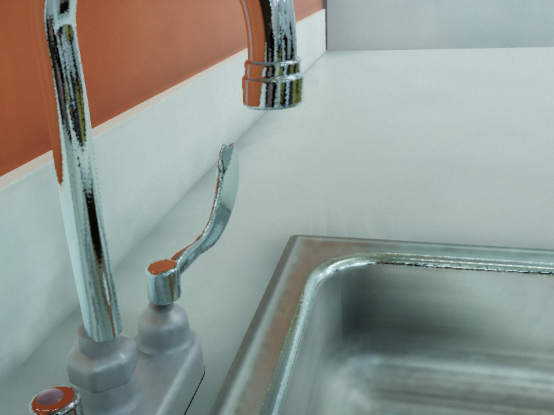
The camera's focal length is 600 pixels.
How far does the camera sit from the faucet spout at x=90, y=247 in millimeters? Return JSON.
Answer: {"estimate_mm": 244}
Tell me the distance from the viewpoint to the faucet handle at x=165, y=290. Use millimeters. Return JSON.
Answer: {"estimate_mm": 304}
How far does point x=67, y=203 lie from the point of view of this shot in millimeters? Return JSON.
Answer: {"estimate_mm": 236}
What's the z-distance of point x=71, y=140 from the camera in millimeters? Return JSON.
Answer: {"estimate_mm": 226}
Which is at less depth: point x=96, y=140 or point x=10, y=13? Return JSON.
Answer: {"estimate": "point x=10, y=13"}
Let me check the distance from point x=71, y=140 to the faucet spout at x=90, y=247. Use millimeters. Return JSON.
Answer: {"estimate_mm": 46}
